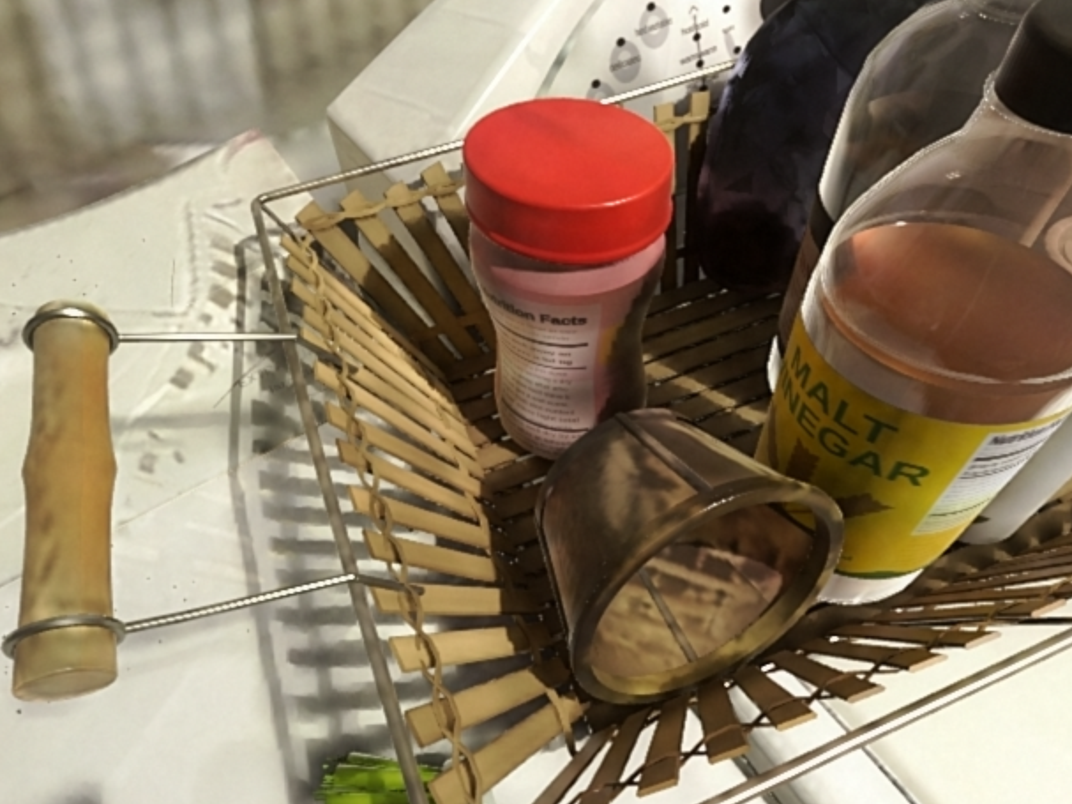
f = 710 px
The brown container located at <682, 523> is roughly 3.7 in across.
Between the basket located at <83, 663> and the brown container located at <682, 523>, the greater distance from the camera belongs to the brown container.
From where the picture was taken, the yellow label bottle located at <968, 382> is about 6.2 in away.
